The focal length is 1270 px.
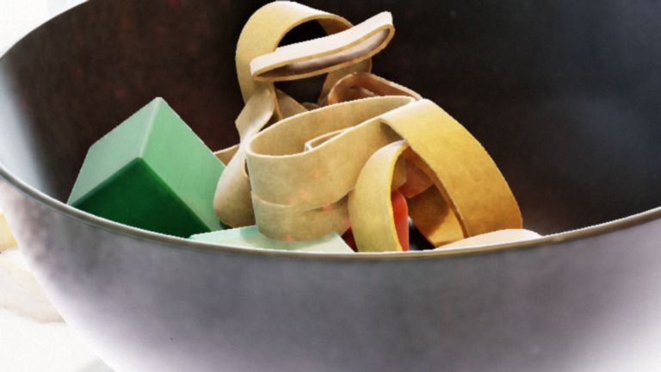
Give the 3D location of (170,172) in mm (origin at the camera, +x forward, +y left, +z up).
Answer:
(277, 35, 3)

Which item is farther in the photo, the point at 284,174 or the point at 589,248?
the point at 284,174

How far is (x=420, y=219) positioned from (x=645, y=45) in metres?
0.07

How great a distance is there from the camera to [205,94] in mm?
333

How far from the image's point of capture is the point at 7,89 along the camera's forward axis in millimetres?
273

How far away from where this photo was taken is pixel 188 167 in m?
0.28

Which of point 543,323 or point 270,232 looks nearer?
point 543,323

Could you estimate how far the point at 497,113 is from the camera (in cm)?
33.9

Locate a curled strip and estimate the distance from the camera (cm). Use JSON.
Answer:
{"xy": [481, 192], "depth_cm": 27.4}

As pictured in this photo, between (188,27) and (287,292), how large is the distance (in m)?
0.15

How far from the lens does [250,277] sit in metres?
0.19

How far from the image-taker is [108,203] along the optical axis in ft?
0.90

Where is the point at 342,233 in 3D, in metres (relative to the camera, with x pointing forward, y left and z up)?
(0.279, -0.003, -0.011)

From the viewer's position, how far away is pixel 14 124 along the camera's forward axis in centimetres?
27.3

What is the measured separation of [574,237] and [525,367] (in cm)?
2.6

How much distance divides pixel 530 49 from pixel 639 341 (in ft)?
0.45

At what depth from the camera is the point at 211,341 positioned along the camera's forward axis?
206mm

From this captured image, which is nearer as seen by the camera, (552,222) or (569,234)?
(569,234)
